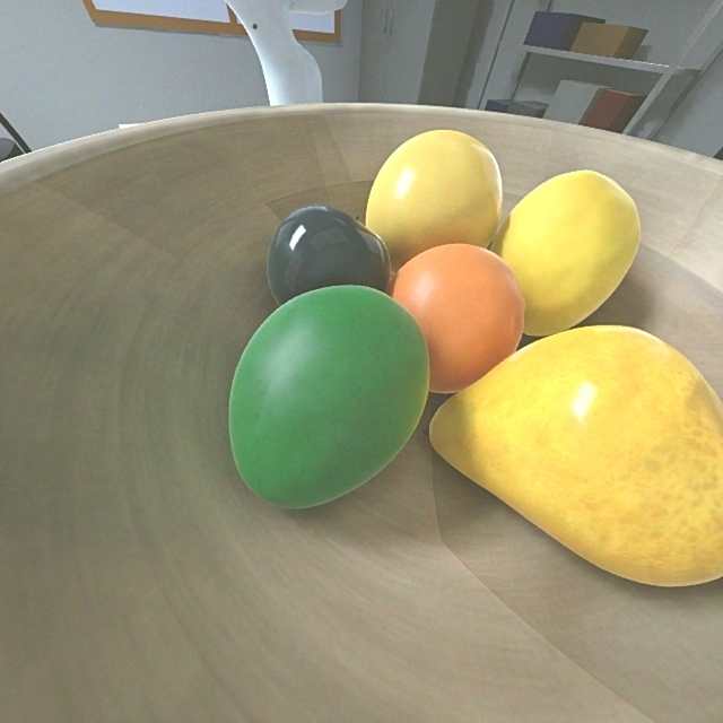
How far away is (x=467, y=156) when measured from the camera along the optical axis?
4.71 inches

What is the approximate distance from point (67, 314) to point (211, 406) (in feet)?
0.152

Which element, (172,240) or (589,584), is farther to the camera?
(172,240)

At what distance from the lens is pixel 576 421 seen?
0.213 feet

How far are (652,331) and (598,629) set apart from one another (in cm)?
14.7

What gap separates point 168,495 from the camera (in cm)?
6.3

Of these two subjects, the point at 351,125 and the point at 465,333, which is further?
the point at 351,125

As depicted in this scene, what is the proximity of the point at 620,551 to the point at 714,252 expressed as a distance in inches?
6.71

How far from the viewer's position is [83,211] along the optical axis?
0.084 metres

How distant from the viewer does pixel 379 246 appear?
0.116 metres

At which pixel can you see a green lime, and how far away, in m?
(290, 388), 0.062 m

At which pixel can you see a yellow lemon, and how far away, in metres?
[575,271], 0.116 metres

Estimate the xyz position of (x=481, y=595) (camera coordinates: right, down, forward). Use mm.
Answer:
(36, 71, 75)

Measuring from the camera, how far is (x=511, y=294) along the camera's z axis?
10.5 centimetres

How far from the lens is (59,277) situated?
0.238ft

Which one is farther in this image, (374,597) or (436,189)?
(436,189)

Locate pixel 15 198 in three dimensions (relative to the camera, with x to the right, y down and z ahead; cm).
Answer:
(-9.8, -4.6, 7.0)

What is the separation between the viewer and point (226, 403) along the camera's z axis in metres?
0.097

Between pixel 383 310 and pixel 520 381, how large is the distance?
0.052m

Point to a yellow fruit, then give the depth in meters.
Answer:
(646, 434), 0.057 meters
